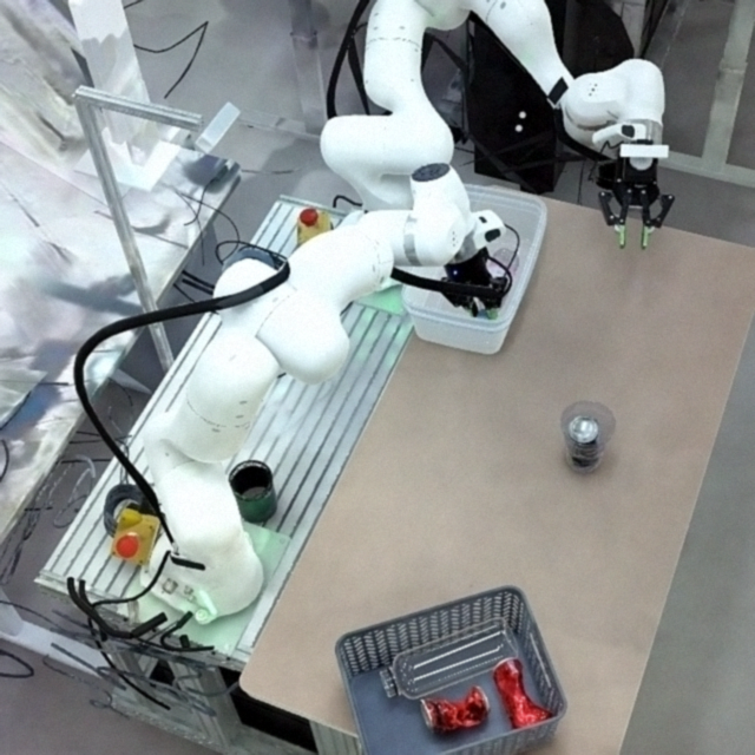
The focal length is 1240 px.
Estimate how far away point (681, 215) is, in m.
3.704
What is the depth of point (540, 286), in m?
2.452
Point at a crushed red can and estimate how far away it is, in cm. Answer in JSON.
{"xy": [448, 720], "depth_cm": 188.8}
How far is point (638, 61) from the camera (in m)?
2.277
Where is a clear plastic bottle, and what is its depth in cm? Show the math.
Pixel: (479, 651)
Endpoints: (383, 685), (512, 635)
Size in the image = sqrt((512 - 383)^2 + (685 - 635)^2) = 138 px
Actual size ≈ 21.6 cm
Depth = focal length * actual size / size in the image = 1240 * 21.6 / 138 = 194.1 cm
